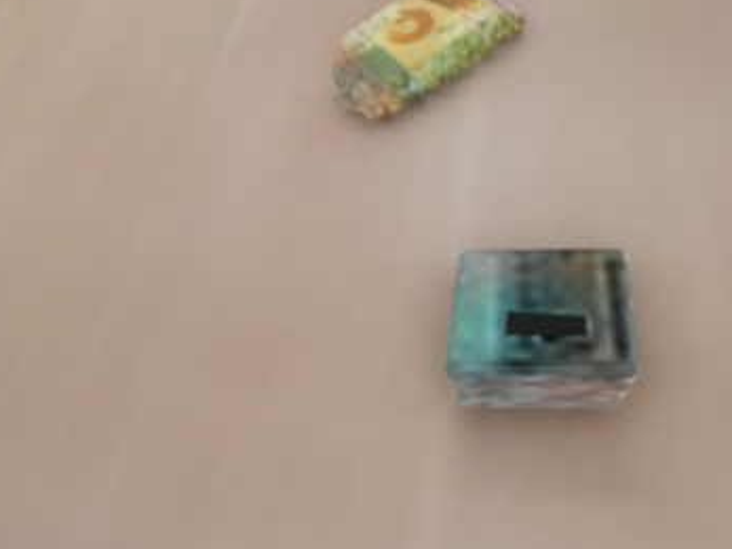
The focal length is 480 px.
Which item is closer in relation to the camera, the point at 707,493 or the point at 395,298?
the point at 707,493

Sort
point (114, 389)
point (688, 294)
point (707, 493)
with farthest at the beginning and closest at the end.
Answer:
point (114, 389) > point (688, 294) > point (707, 493)

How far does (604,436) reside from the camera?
3.37 inches

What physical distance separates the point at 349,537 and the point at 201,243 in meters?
0.09

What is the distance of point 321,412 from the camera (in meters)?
0.11

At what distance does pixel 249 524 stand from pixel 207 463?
17mm

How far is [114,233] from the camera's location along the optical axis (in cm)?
15.4

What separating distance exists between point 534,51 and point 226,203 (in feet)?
0.34

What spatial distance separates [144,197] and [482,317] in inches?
4.56

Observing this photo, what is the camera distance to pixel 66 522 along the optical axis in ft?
0.36

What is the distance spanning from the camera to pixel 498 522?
0.274 feet

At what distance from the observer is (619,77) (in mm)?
135

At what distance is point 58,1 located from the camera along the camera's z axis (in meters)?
0.24

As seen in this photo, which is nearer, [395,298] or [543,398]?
[543,398]

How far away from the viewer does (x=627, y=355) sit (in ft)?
0.24

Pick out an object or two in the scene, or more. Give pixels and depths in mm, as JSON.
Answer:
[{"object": "small yellow wrapped candy", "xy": [378, 47], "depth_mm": 151}, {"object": "small dark green block", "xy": [545, 296], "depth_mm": 84}]

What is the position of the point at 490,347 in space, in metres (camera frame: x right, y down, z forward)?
(0.023, 0.013, 0.081)

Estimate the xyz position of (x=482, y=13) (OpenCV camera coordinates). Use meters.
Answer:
(0.038, -0.079, 0.149)
